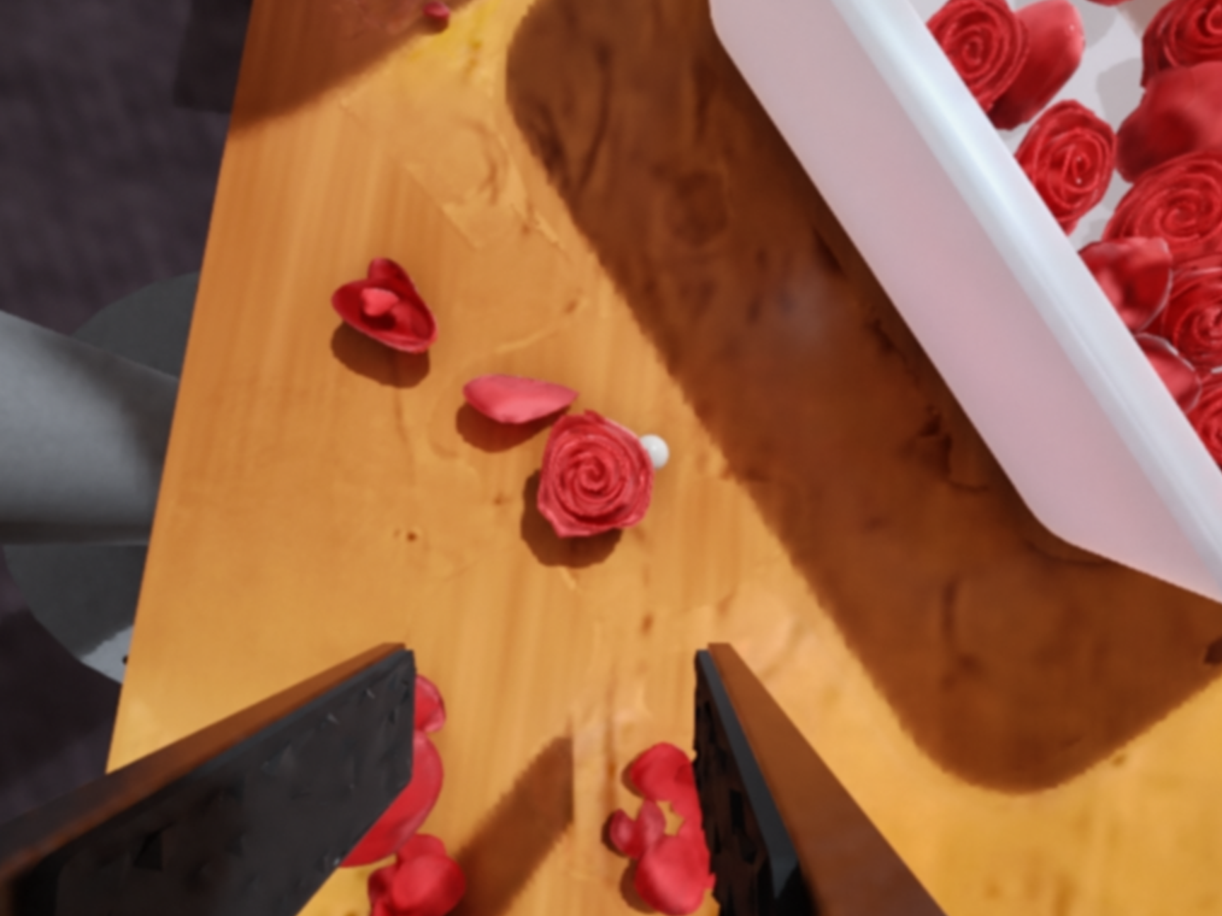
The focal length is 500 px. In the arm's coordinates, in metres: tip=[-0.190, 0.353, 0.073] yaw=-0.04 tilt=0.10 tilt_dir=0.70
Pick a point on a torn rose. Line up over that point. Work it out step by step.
Torn rose: pixel (414, 870)
Spot straight below the gripper: (577, 640)
Offset right in the image ≈ -0.041 m
Offset up in the image ≈ -0.056 m
Image right, in the arm's axes = (cos(yaw), sin(yaw)) = (cos(-0.04), sin(-0.04)) = (0.999, -0.040)
Image up, in the arm's axes = (-sin(yaw), cos(yaw)) = (0.040, 0.999)
Move = offset right × image right + offset up × image up = -0.041 × (0.999, -0.040) + (-0.056) × (0.040, 0.999) = (-0.043, -0.054) m
Target = tip + move = (-0.190, 0.353) + (-0.043, -0.054) = (-0.233, 0.299) m
Length of the move = √((-0.043)² + (-0.054)²) = 0.069 m
Lined up already (within 0.02 m)? 0.069 ≥ 0.02, so no
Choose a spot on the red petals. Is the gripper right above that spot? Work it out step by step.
Red petals: pixel (662, 886)
Spot straight below the gripper: (577, 640)
Offset right in the image ≈ 0.024 m
Offset up in the image ≈ -0.063 m
Image right, in the arm's axes = (cos(yaw), sin(yaw)) = (cos(-0.04), sin(-0.04)) = (0.999, -0.040)
Image up, in the arm's axes = (-sin(yaw), cos(yaw)) = (0.040, 0.999)
Move = offset right × image right + offset up × image up = 0.024 × (0.999, -0.040) + (-0.063) × (0.040, 0.999) = (0.021, -0.064) m
Target = tip + move = (-0.190, 0.353) + (0.021, -0.064) = (-0.169, 0.289) m
Length of the move = √(0.021² + (-0.064)²) = 0.067 m
Lined up (within 0.02 m)? 0.067 ≥ 0.02, so no
